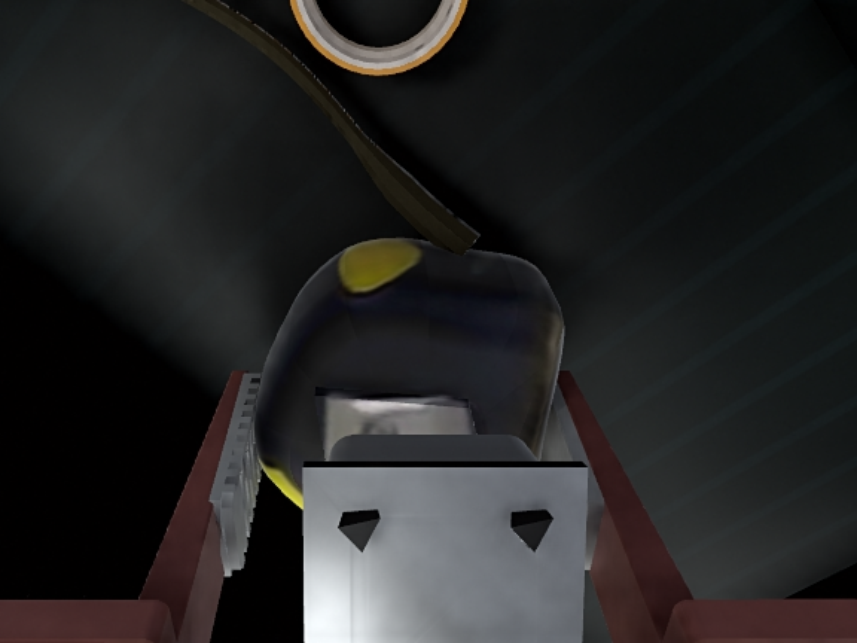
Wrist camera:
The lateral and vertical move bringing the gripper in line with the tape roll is 15 mm to the left and 79 mm up.
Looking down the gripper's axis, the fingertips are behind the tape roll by 15 mm.
